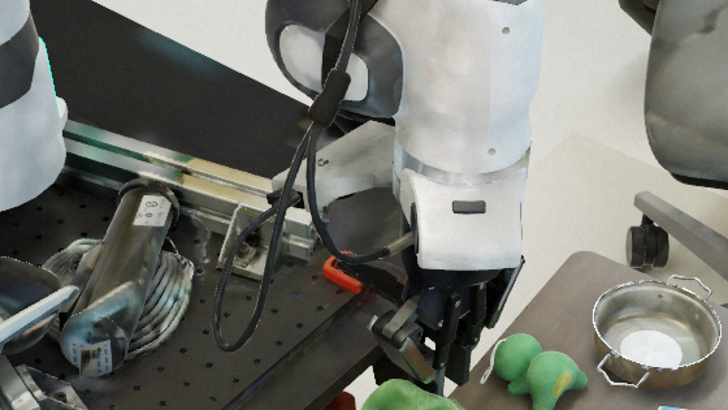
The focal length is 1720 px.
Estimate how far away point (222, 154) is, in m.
1.50
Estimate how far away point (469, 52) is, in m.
1.02
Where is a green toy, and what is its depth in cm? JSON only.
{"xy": [527, 367], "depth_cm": 129.1}
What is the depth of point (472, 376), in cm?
131.0
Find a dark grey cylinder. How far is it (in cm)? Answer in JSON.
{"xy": [83, 264], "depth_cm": 129.5}
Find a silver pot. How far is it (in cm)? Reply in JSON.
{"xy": [642, 337], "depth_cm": 135.3}
